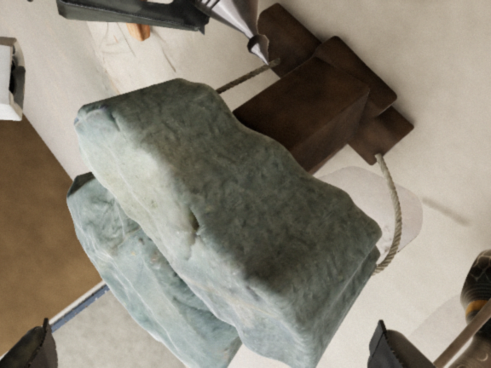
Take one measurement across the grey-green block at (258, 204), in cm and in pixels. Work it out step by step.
Physical size ≈ 41.2 cm
Opposite edges: (107, 285), (411, 123)
Apparent size = √((411 - 107)² + (285 - 123)²) = 344 px
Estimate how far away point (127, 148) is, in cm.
32.6
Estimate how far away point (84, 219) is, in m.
0.53
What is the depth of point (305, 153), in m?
0.40
